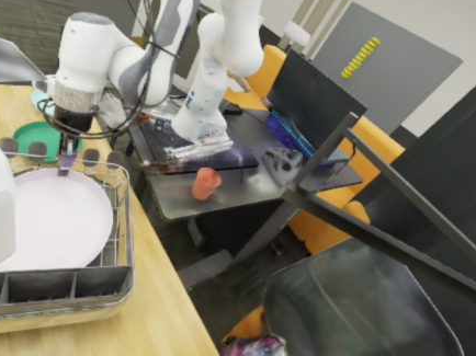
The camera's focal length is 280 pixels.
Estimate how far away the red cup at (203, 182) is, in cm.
92.1
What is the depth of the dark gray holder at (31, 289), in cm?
43.0
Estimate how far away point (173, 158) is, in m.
0.894
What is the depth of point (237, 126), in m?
1.348
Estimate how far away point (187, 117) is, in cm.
92.8
